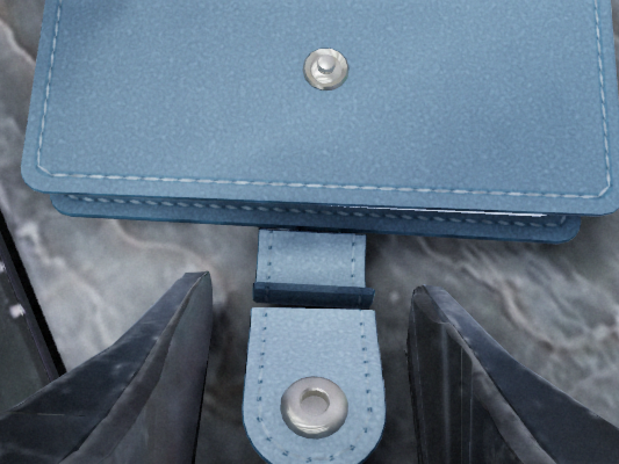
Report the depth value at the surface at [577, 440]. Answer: 83 mm
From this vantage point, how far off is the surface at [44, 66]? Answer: 145 mm
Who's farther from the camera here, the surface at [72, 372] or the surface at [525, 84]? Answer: The surface at [525, 84]
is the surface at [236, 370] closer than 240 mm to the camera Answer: Yes
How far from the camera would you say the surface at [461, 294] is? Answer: 159 mm
